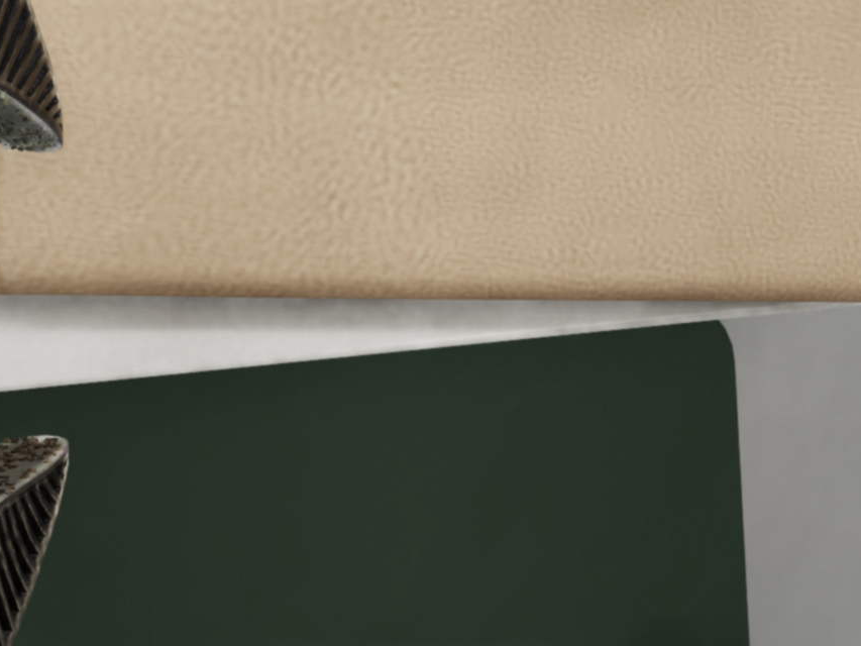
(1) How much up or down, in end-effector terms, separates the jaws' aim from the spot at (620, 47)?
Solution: It's 0.066m up.
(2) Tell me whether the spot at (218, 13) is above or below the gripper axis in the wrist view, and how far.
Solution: A correction of 0.069m up.
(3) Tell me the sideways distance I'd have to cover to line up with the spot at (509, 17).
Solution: 0.086m right to line up with the spot at (509, 17).
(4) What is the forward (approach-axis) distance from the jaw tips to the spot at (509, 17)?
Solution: Around 0.089m forward.
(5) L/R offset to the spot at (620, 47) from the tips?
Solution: Approximately 0.116m right.
